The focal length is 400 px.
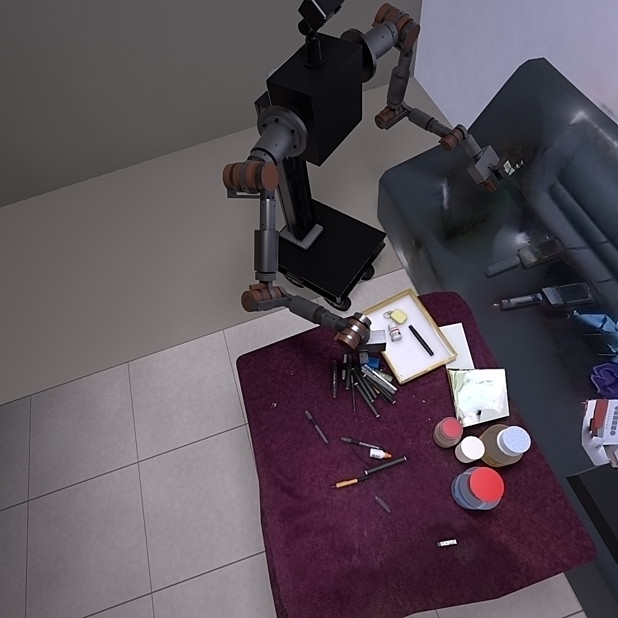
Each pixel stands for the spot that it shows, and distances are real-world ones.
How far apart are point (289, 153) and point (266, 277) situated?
17.87 inches

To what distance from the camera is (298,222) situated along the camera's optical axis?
2.055 m

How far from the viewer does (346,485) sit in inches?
51.28

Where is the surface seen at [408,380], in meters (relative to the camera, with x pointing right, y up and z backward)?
(0.345, -0.249, -1.404)

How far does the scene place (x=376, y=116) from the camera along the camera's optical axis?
5.873 feet

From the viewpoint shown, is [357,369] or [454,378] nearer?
[454,378]

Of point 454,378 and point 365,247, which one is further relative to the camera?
point 365,247

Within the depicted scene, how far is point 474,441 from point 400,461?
0.791ft

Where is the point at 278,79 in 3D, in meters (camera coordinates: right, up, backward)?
(-0.096, 0.722, -1.270)

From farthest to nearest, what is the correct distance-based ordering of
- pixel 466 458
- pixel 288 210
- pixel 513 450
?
pixel 288 210 → pixel 466 458 → pixel 513 450

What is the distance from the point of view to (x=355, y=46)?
1.302m

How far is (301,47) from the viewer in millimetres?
1334

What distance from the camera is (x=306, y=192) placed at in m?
2.003

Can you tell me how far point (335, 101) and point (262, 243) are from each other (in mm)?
558

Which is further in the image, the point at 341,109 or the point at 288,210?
the point at 288,210

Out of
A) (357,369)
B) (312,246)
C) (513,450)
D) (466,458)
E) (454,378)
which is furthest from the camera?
(312,246)

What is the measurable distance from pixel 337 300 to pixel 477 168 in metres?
0.884

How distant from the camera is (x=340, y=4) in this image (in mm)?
1120

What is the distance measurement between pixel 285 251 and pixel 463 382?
1209 mm

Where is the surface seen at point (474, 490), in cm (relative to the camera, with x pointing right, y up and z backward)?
(43.4, -47.5, -105.8)

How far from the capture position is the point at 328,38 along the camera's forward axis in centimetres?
134.0

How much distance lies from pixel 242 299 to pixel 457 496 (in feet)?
2.847

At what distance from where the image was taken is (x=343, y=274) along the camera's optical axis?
209.7 cm
